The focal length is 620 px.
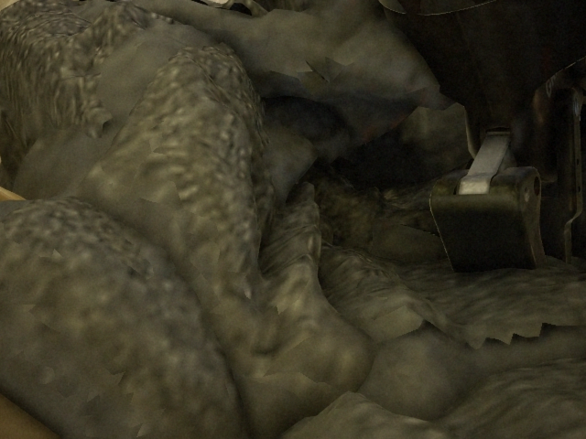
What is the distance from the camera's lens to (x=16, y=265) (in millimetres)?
134

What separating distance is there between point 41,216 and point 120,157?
27mm

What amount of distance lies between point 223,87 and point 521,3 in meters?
0.084

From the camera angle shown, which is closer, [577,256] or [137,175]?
[137,175]

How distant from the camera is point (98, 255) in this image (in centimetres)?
14.0

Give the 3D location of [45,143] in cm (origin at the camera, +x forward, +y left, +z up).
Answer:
(19.0, 7.5, 2.3)

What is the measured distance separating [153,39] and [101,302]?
89 mm

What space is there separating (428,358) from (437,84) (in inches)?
3.74

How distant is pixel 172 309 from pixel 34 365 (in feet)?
0.100

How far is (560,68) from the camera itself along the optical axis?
0.178 m

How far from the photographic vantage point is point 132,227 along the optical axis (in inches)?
6.07

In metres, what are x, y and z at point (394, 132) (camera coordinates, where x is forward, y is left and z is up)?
(0.312, -0.051, 0.044)

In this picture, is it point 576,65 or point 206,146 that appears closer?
point 206,146

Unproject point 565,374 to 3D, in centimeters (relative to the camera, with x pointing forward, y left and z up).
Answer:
(12.7, -5.6, -3.2)

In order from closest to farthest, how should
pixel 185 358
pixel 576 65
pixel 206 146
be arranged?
pixel 185 358 → pixel 206 146 → pixel 576 65

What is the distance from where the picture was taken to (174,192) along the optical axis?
0.153 metres

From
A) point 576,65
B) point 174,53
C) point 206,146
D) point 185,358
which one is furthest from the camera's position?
point 576,65

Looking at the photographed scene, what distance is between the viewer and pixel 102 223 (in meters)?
0.149

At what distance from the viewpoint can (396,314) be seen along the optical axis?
151 mm

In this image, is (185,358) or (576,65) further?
(576,65)

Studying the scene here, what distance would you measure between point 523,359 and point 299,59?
0.117 meters

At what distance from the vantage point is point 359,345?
147mm

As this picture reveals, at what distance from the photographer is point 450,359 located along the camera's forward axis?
5.53 inches
